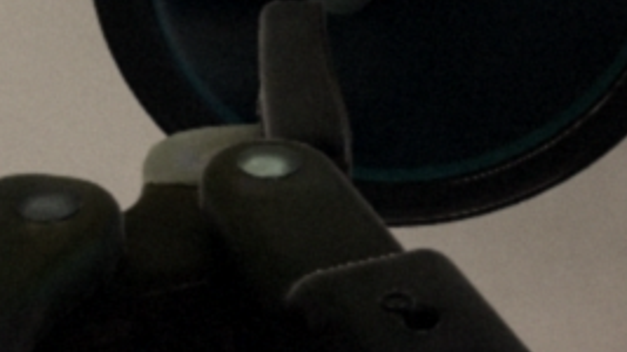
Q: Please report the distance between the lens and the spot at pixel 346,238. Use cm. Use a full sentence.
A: The range from the camera to the spot at pixel 346,238 is 11.5 centimetres.
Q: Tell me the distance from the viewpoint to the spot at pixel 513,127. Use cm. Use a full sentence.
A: Relative to the camera, the spot at pixel 513,127 sits at a depth of 25.6 centimetres.
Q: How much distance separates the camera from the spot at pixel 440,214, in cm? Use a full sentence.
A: Relative to the camera, the spot at pixel 440,214 sits at a depth of 25.4 centimetres.
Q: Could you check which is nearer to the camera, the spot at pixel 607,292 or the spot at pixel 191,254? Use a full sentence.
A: Of the spot at pixel 607,292 and the spot at pixel 191,254, the camera is closer to the spot at pixel 191,254.
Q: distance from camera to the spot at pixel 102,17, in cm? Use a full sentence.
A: Relative to the camera, the spot at pixel 102,17 sits at a depth of 23.2 centimetres.
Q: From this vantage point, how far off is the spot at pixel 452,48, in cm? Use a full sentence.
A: The z-distance from the camera to the spot at pixel 452,48 is 28.9 centimetres.
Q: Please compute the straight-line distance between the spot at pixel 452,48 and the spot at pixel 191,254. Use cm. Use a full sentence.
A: The Euclidean distance from the spot at pixel 452,48 to the spot at pixel 191,254 measures 17.3 centimetres.
